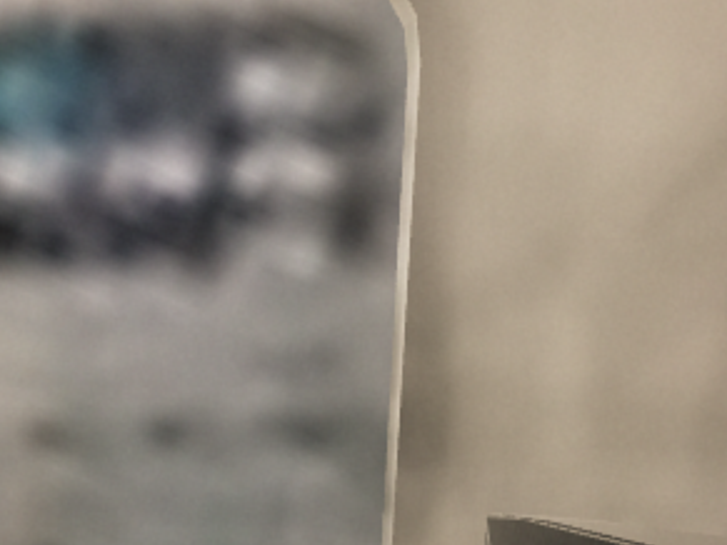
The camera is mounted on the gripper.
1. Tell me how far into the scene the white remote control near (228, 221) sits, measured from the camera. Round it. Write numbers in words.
fourteen centimetres
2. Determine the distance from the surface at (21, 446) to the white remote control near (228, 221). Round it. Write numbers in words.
three centimetres
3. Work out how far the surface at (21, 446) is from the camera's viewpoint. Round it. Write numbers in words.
fourteen centimetres
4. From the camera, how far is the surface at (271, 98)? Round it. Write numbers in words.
thirteen centimetres
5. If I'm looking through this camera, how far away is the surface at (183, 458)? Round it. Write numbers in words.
fifteen centimetres
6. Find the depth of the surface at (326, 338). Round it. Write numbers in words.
fourteen centimetres
